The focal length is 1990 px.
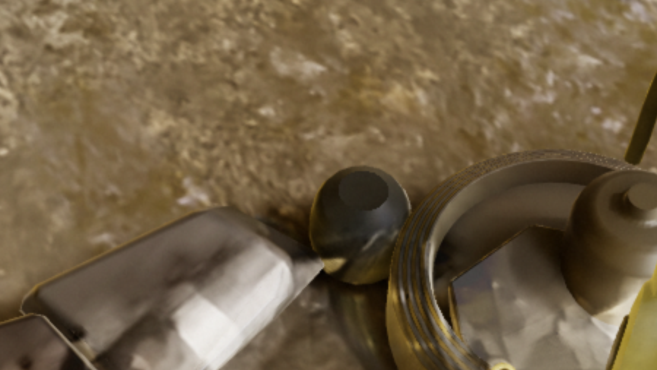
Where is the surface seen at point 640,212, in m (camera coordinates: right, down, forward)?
(0.180, 0.016, 1.164)

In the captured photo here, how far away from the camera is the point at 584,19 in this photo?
4.712 feet

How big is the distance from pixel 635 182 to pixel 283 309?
9.22 inches

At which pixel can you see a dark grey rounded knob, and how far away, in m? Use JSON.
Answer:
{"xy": [374, 221], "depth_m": 1.247}

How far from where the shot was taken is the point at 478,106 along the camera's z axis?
1.383 meters

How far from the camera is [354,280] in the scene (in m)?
1.279

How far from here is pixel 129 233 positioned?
130.3 cm

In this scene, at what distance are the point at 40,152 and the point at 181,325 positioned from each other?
209mm

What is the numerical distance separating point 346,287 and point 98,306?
173mm

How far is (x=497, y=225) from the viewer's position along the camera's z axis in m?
1.257

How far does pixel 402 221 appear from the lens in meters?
1.258

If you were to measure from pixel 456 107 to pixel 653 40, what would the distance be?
0.158 m

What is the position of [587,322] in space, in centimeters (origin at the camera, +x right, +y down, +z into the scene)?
(15.5, 8.2, 120.2)

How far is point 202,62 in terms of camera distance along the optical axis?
1397 millimetres

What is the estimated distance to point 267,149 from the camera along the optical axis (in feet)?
4.432
